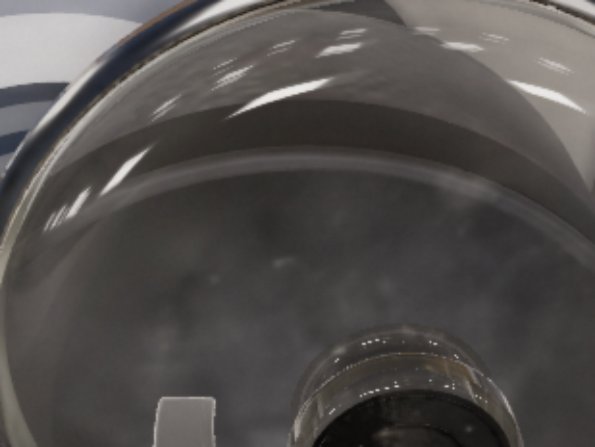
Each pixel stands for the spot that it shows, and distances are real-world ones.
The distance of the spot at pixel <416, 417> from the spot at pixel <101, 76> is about 6.0 cm.
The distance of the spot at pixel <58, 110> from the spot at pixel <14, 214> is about 1.6 cm.
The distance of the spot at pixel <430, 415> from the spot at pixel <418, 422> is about 0.2 cm.
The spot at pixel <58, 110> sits 18.0 cm from the camera.
